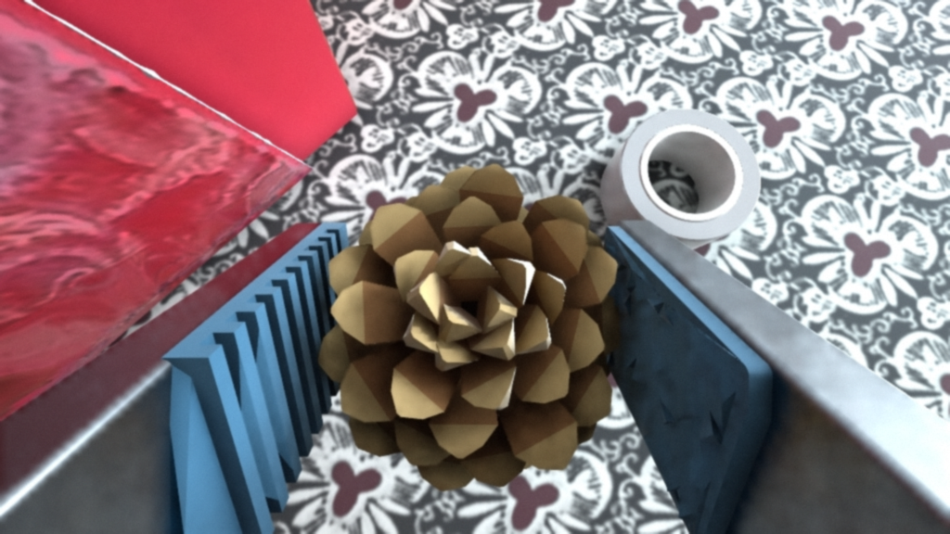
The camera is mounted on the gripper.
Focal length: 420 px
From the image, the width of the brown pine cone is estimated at 1.7 inches.
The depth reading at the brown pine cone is 1.9 inches.
